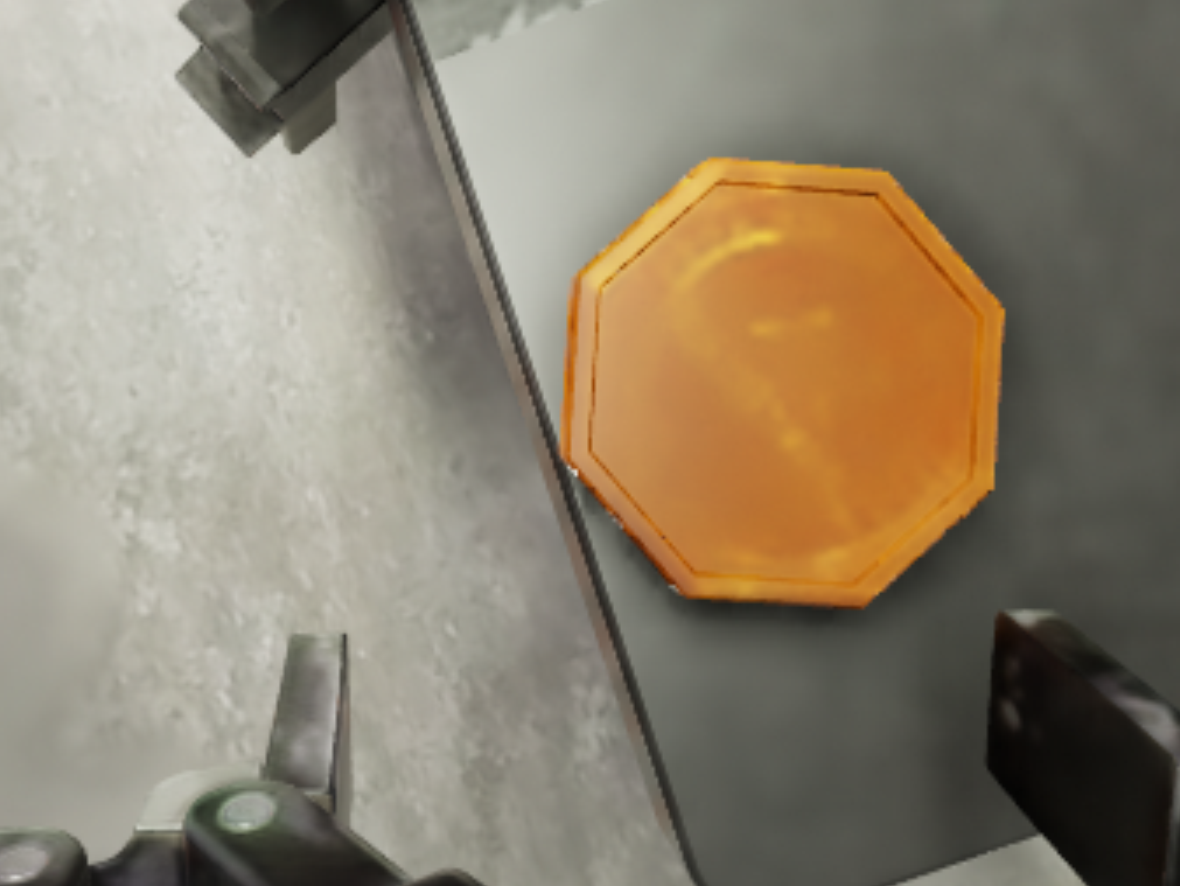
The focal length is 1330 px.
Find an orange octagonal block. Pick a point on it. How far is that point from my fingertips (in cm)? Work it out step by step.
Where the fingertips would meet: at (652, 664), depth ≈ 17.1 cm
Orange octagonal block: at (796, 460), depth ≈ 19.3 cm
Ahead = object depth - fingertip depth = 19.3 - 17.1 = 2.2 cm
Right of the fingertips ≈ 2.5 cm
Down from the fingertips ≈ -2.5 cm
Straight-line distance = sqrt(ahead^2 + right^2 + down^2) = sqrt(2.2^2 + 2.5^2 + (-2.5)^2) = 4.2 cm
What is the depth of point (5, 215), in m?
0.995
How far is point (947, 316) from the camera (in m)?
0.194
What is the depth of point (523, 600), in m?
1.005
